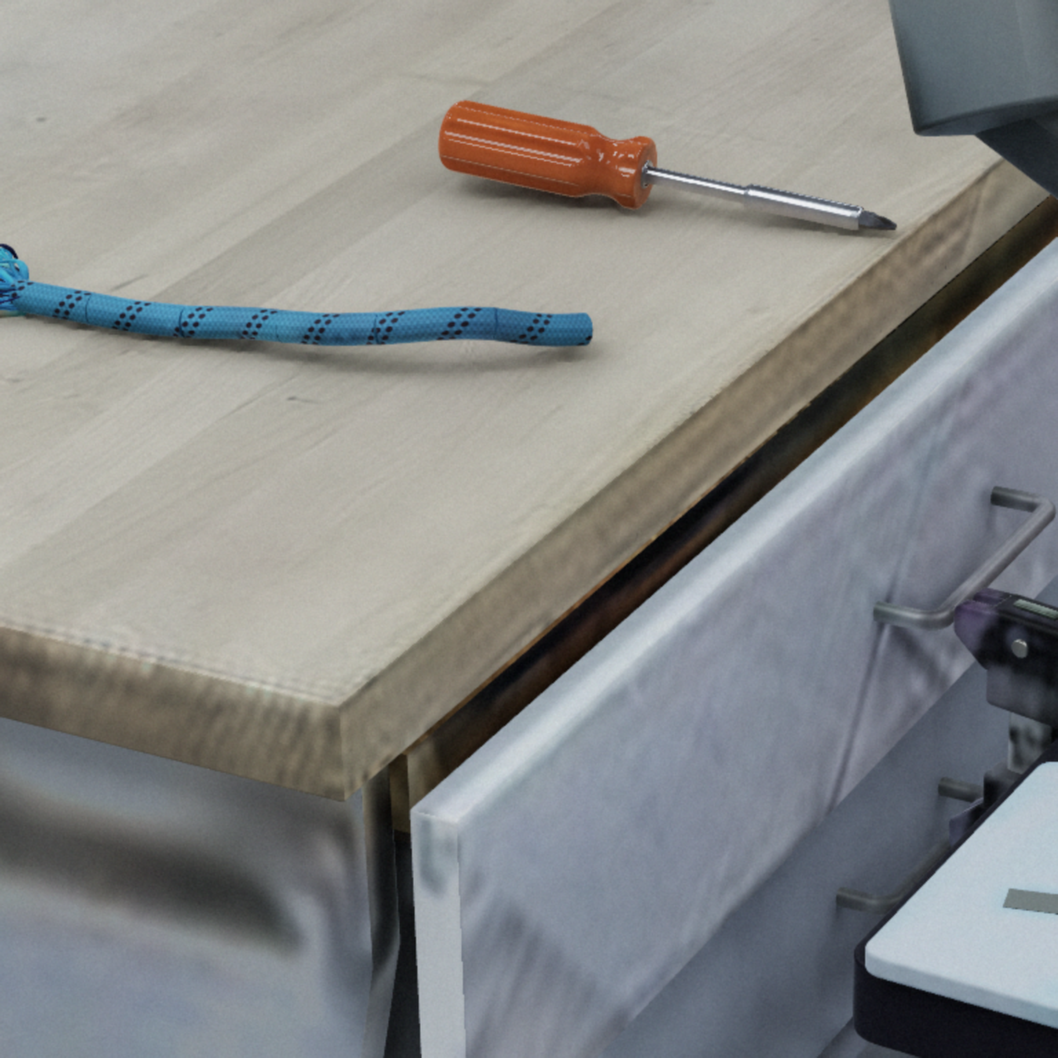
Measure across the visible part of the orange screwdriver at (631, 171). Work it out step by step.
Real size ≈ 18.8 cm
Opposite edges: (439, 132), (896, 225)
Size in pixels = √((896 − 439)² + (225 − 132)²) = 466 px
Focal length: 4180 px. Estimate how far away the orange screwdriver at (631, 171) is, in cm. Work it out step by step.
Distance from the camera = focal length × real size ÷ size in pixels = 4180 × 18.8 ÷ 466 = 168.6 cm
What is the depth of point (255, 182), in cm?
170.1
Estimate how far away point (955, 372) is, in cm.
163.6
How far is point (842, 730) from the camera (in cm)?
160.3
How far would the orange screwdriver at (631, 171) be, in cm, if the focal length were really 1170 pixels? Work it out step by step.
Distance from the camera = focal length × real size ÷ size in pixels = 1170 × 18.8 ÷ 466 = 47.2 cm
